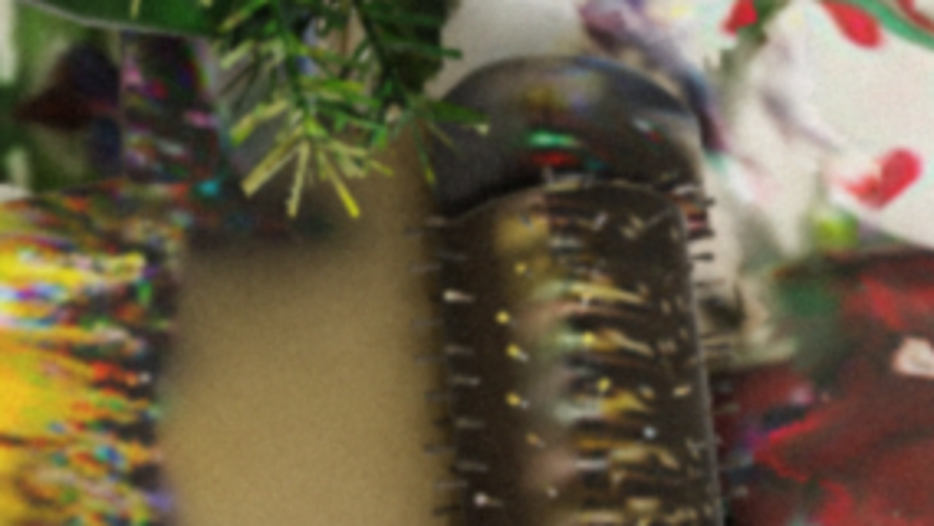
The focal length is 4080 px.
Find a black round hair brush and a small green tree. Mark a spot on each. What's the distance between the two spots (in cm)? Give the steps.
Black round hair brush: pixel (600, 261), depth ≈ 73.8 cm
Small green tree: pixel (238, 8), depth ≈ 74.5 cm
Difference across the image ≈ 8.1 cm
Depth difference = 74.5 − 73.8 = 0.7 cm
Total distance = √(difference across the image² + depth difference²) = √(8.1² + 0.7²) = 8.1 cm
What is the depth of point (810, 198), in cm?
78.3
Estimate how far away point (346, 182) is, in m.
0.781
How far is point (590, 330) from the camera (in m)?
0.740
